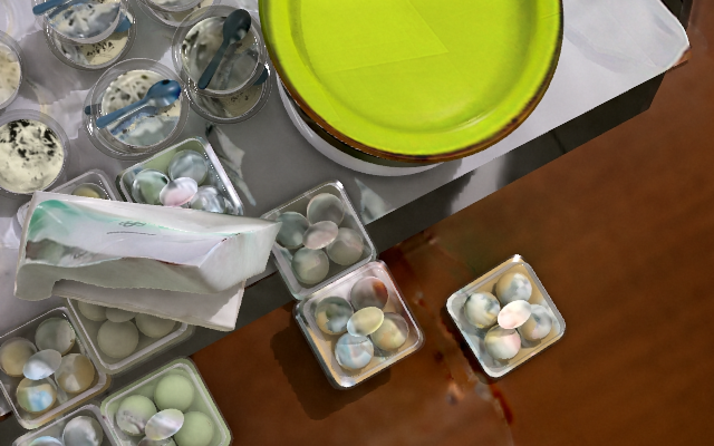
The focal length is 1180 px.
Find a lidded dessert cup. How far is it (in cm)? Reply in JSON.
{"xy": [228, 65], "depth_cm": 99.0}
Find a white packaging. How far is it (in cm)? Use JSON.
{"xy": [205, 288], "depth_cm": 86.4}
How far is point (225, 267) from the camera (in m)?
0.87
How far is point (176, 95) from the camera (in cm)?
97.7
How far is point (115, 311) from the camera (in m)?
0.96
